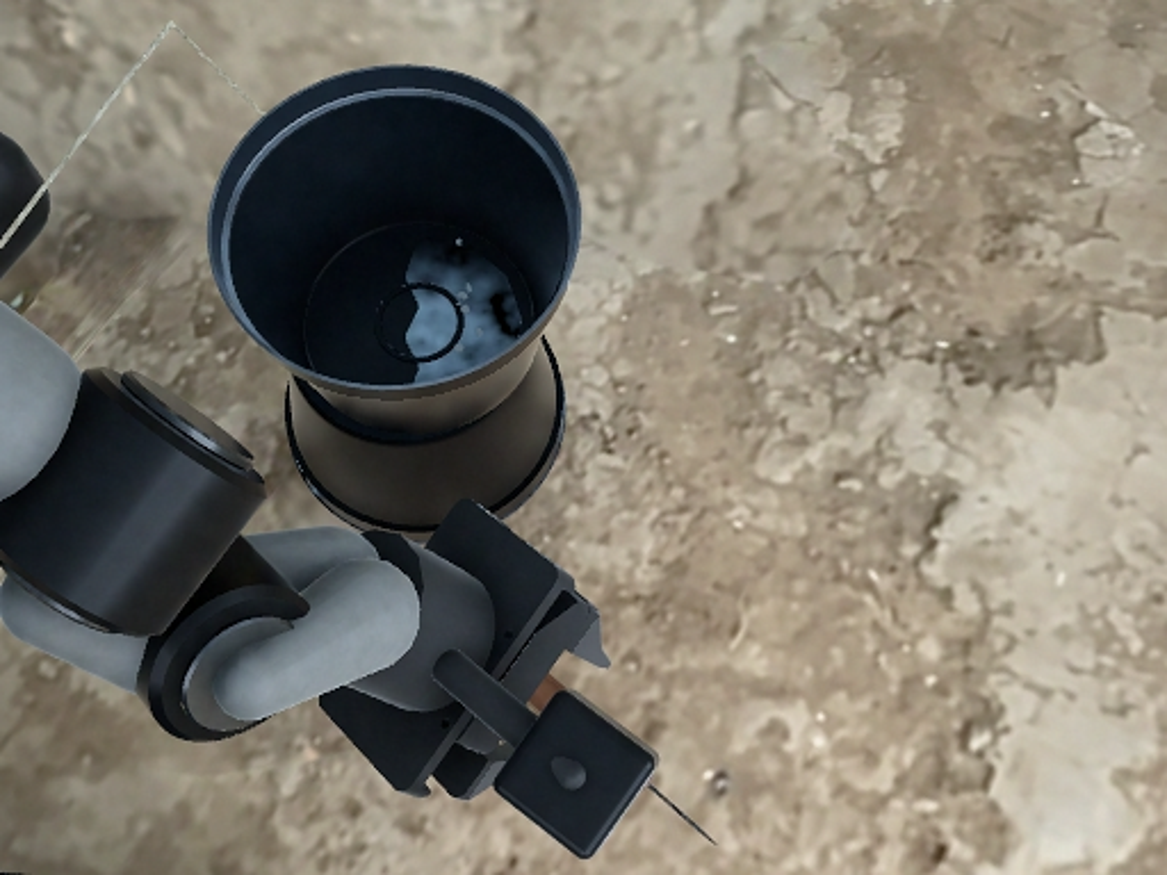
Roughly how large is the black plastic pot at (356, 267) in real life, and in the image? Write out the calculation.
Real span ≈ 15.4 cm
Edges: (230, 156), (551, 316)
Apparent span = sqrt((551 - 230)^2 + (316 - 156)^2) = 359 px
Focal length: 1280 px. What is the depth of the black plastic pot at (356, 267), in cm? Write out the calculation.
Distance = focal length * real span / apparent span = 1280 * 15.4 / 359 = 54.9 cm
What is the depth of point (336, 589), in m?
0.426
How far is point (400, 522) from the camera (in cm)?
63.2
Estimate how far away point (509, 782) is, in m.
0.431
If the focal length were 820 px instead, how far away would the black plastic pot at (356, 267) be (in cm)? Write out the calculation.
Distance = focal length * real span / apparent span = 820 * 15.4 / 359 = 35.2 cm
